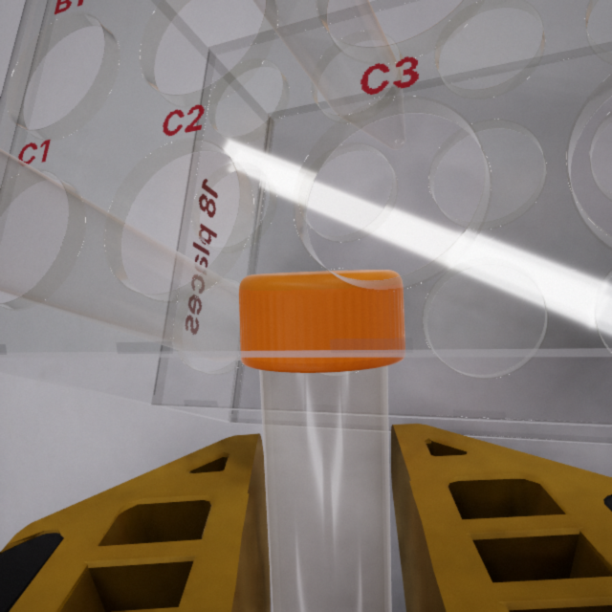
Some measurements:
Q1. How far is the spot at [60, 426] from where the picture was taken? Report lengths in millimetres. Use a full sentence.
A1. The spot at [60, 426] is at a depth of 164mm.

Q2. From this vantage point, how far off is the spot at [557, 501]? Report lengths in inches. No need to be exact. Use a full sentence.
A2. The estimated depth of the spot at [557, 501] from the camera is 3in.

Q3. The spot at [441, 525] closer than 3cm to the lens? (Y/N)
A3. N

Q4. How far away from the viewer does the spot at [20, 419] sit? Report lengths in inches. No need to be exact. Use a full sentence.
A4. The z-distance from the camera to the spot at [20, 419] is 7in.

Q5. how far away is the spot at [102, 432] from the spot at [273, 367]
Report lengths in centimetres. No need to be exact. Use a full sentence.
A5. From the spot at [273, 367] to the spot at [102, 432] it is 10cm.

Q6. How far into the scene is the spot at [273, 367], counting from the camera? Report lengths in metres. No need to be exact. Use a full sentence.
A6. The distance between the lens and the spot at [273, 367] is 0.07m.

